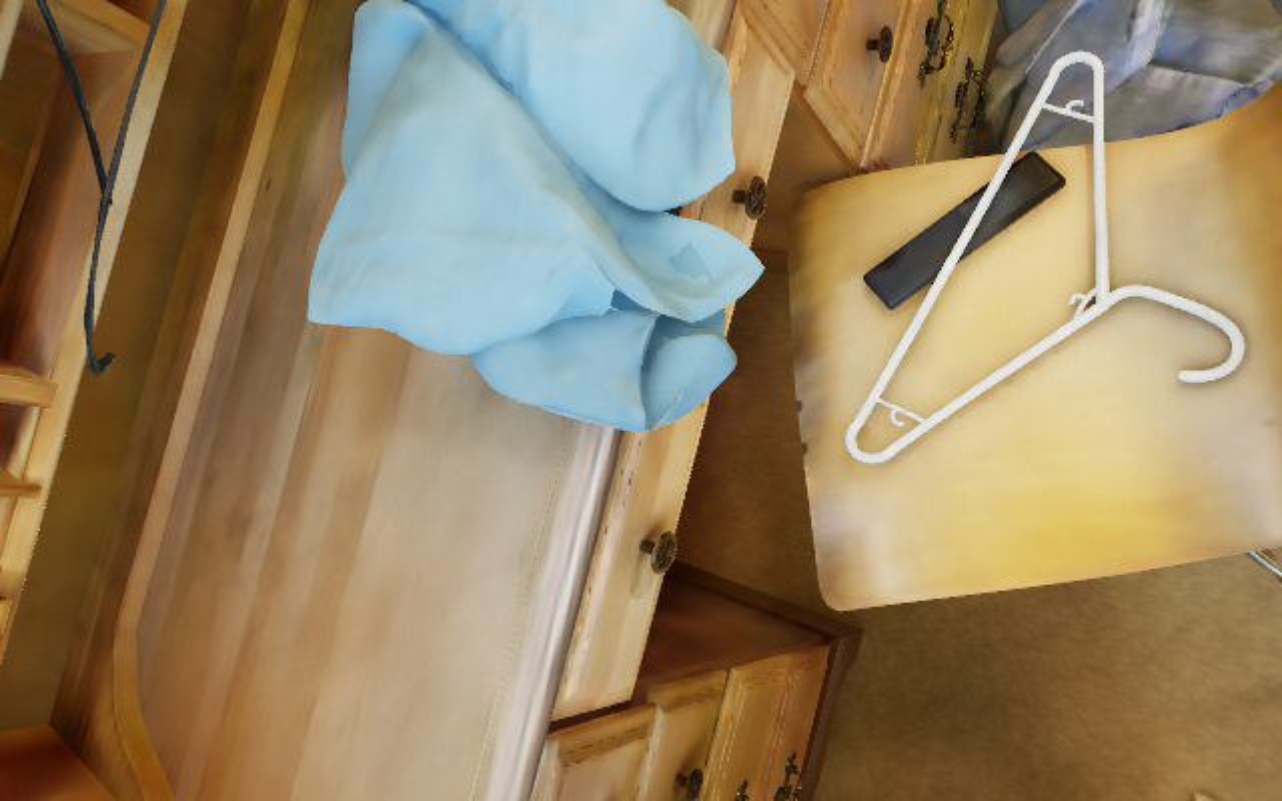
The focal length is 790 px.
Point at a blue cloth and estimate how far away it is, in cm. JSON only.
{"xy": [475, 147], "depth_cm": 45.6}
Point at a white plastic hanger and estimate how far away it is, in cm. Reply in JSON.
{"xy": [1124, 291], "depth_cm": 65.9}
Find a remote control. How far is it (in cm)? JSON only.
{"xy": [936, 241], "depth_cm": 74.4}
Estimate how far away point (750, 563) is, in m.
1.272
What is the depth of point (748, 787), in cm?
87.4
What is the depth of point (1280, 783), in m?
0.895
